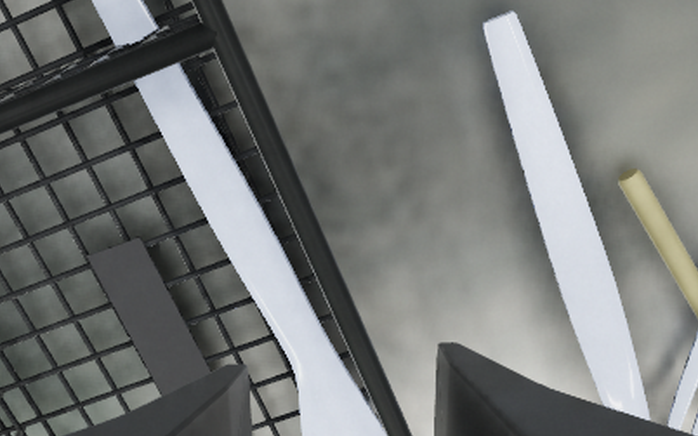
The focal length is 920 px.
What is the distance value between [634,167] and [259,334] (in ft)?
0.28

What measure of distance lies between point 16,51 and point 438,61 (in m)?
0.08

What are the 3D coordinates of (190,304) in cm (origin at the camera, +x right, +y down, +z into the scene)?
(-3.4, 1.9, 19.6)

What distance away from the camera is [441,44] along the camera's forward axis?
17.5cm

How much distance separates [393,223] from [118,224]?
55 mm

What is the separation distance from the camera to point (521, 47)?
17.0 cm

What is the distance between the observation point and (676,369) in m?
0.20

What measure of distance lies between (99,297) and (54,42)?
0.05 meters

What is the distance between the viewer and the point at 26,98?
0.13 metres

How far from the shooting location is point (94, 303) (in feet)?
0.65

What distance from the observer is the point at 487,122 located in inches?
7.06

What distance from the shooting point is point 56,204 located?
0.19 meters

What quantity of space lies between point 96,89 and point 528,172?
0.08 meters

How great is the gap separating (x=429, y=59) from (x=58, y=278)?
0.09 meters

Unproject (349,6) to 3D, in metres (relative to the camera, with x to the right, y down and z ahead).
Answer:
(0.000, -0.039, 0.173)

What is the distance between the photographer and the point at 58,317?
0.653 feet

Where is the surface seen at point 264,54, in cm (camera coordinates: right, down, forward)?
(-1.6, -3.1, 17.7)

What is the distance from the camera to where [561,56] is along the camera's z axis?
174mm
